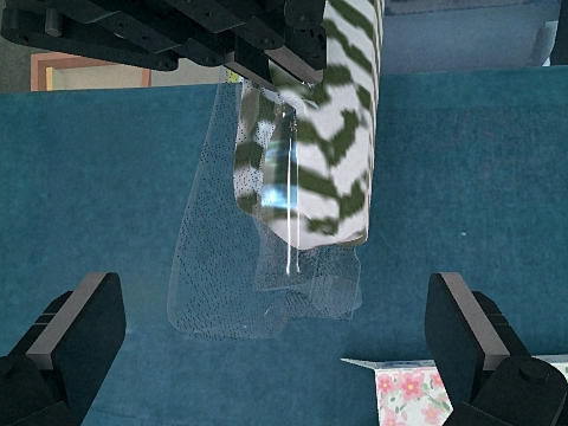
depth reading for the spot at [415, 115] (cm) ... 46.9
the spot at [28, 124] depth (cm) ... 54.5
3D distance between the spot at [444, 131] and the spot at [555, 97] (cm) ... 10.2
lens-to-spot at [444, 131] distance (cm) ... 46.2
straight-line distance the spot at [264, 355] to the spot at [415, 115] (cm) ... 26.6
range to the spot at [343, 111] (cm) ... 23.2
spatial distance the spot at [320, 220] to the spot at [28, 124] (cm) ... 45.1
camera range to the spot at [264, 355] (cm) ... 46.2
